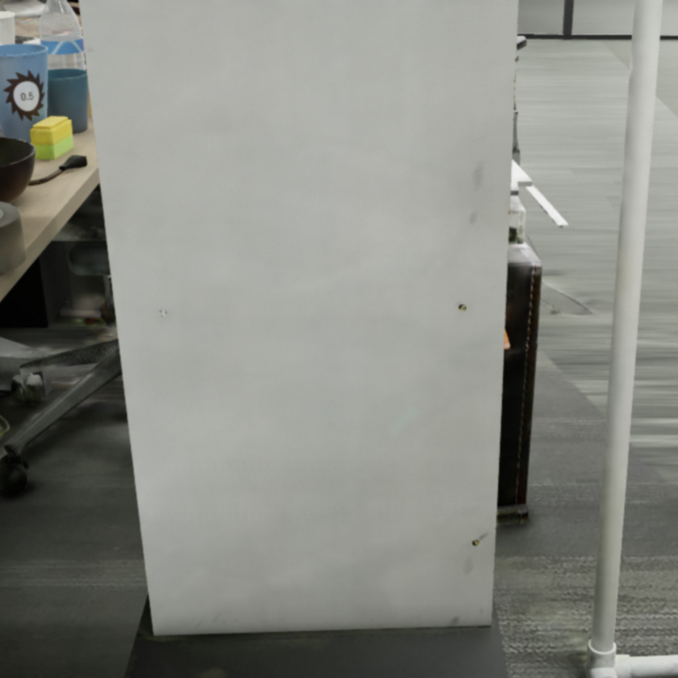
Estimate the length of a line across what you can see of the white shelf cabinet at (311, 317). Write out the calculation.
Physical span ≈ 29.5 cm
Edge pixels: (116, 317), (505, 317)
Span in pixels = 505 − 116 = 389 px
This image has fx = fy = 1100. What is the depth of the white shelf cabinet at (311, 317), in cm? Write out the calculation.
Depth = focal length × physical span ÷ span in pixels = 1100 × 29.5 ÷ 389 = 83.4 cm
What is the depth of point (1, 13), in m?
1.983
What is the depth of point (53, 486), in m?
2.068
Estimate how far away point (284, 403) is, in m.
0.864
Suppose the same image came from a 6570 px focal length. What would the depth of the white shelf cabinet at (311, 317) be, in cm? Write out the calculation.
Depth = focal length × physical span ÷ span in pixels = 6570 × 29.5 ÷ 389 = 498.2 cm
